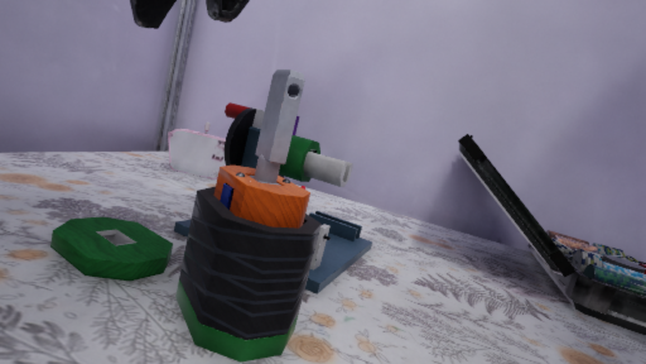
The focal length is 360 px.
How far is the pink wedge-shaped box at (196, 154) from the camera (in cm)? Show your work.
Actual size ≈ 8.1 cm
Opposite edges: (196, 131), (196, 175)
Size in pixels = 175 − 131 = 44 px
Depth = focal length × actual size ÷ size in pixels = 360 × 8.1 ÷ 44 = 66.3 cm
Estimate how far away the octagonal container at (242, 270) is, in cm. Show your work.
Actual size ≈ 8.1 cm
Opposite edges: (221, 355), (255, 222)
Size in pixels = √((255 − 221)² + (355 − 222)²) = 137 px
Depth = focal length × actual size ÷ size in pixels = 360 × 8.1 ÷ 137 = 21.3 cm
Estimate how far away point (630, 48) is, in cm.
70.5
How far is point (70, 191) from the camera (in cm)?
41.3
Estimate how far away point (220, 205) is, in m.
0.219
